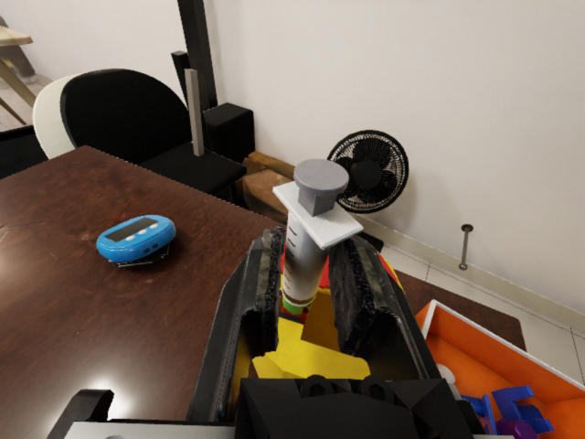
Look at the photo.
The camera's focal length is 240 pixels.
[request] Not the pixel distance, the real one: how far is the syringe at 314,237 from the blue rounded block at 153,239?
[a] 51 cm
[b] 24 cm
[c] 107 cm
[d] 224 cm
[reply] b
[request] Tell me the distance between point 235,350 and point 583,393.
[a] 9 cm
[b] 16 cm
[c] 28 cm
[reply] c
[request] Would you say the blue rounded block at 153,239 lies more than 60 cm from where the camera is?
[a] No
[b] Yes
[reply] a
[request] What's the camera depth reading for the syringe at 314,237?
[a] 5 cm
[b] 8 cm
[reply] b
[request] Seen from the camera, which is farther off, point 525,2 or point 100,120?
[a] point 525,2
[b] point 100,120
[reply] b
[request] Tell me which of point 235,350 and point 583,393 sits nearer to the lens.
[a] point 583,393
[b] point 235,350
[reply] b
[request] So how far away from us is point 377,190 in this picture?
[a] 68 cm
[b] 98 cm
[reply] b
[request] Could you figure out which of point 480,116 and point 307,153 is farther away?
[a] point 480,116
[b] point 307,153
[reply] b
